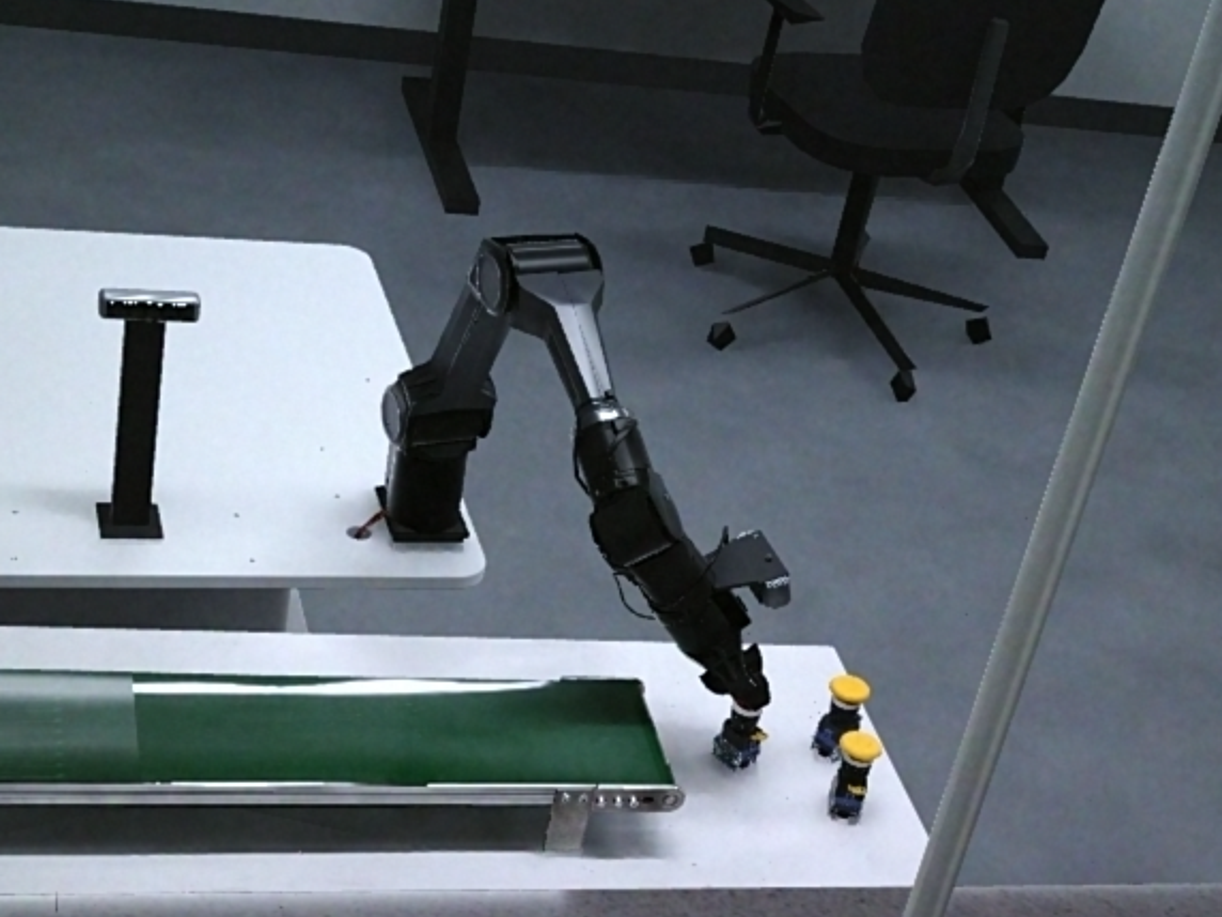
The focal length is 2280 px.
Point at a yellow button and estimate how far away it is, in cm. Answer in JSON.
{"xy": [851, 776], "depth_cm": 199.7}
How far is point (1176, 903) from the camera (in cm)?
185.4
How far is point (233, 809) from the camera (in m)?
1.87
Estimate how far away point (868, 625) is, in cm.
370.0
